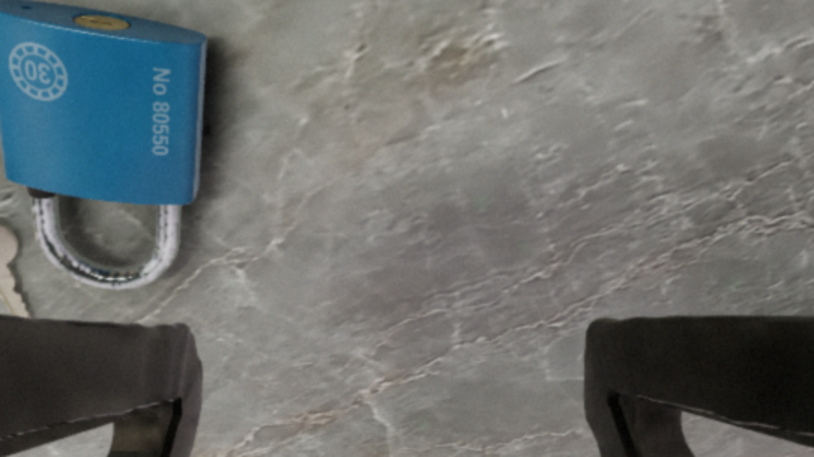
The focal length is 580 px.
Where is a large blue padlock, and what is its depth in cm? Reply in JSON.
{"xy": [143, 145], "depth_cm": 11.4}
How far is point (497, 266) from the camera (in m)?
0.157
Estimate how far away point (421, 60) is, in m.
0.126
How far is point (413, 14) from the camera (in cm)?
12.1
